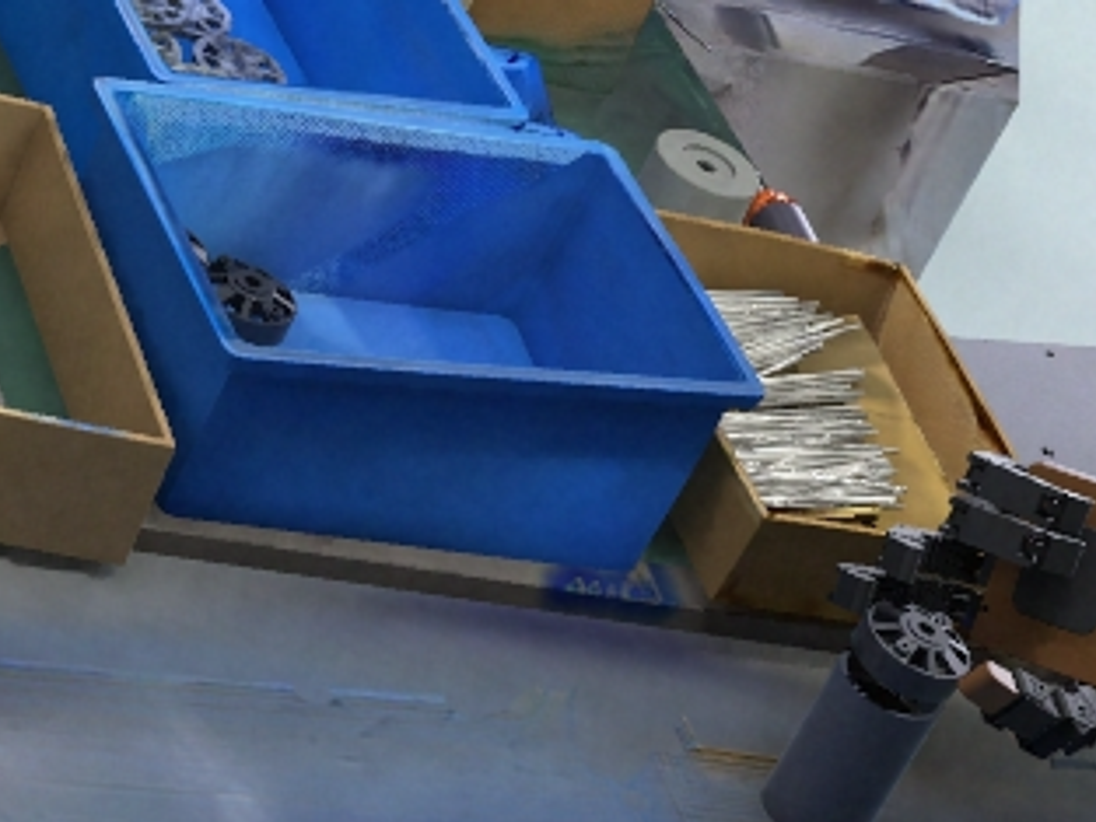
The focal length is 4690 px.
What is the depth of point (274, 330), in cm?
322.1
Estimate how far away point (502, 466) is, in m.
3.089
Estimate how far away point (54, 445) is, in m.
2.919
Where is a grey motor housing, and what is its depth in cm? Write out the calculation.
Position in the image: (856, 767)
Opposite edges: (798, 728), (893, 786)
Span in the image = √((893 - 798)² + (786 - 728)²) = 111 px
Real span ≈ 7.1 cm
Depth = focal length · real span / span in the image = 4690 · 7.1 / 111 = 300.0 cm
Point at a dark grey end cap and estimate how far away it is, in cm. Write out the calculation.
Position in the image: (919, 634)
Opposite edges: (862, 619), (961, 678)
Span in the image = √((961 - 862)² + (678 - 619)²) = 115 px
Real span ≈ 7.2 cm
Depth = focal length · real span / span in the image = 4690 · 7.2 / 115 = 293.6 cm
